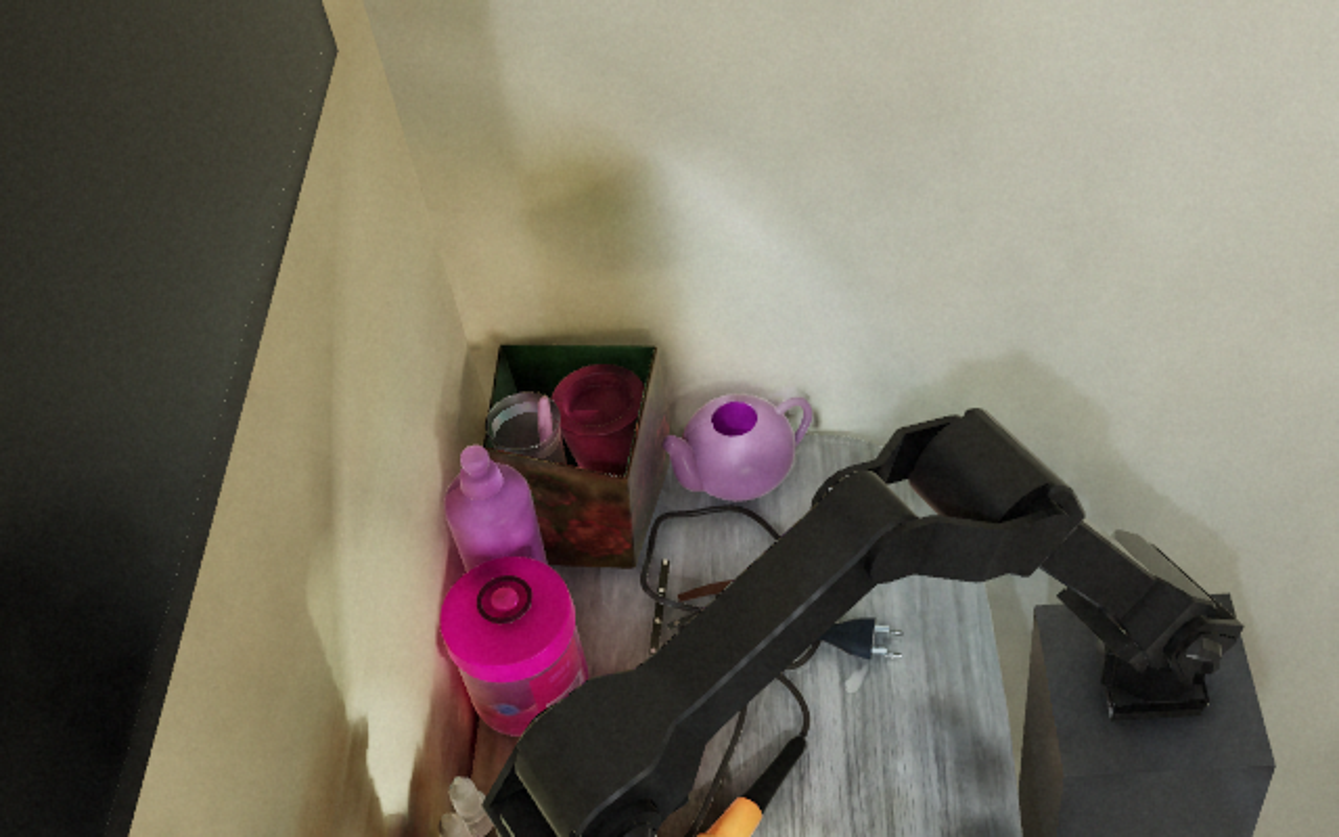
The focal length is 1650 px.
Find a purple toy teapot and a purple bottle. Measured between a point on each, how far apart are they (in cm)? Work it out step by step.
Purple toy teapot: pixel (716, 440), depth ≈ 126.4 cm
Purple bottle: pixel (486, 528), depth ≈ 114.8 cm
Difference across the image ≈ 17.4 cm
Depth difference = 126.4 − 114.8 = 11.6 cm
Straight-line distance = √(difference across the image² + depth difference²) = √(17.4² + 11.6²) = 20.9 cm
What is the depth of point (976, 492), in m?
0.83
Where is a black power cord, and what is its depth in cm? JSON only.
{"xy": [842, 632], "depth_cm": 119.3}
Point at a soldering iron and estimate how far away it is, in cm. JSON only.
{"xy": [745, 823], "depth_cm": 108.7}
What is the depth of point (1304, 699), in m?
1.66
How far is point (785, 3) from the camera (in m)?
1.04
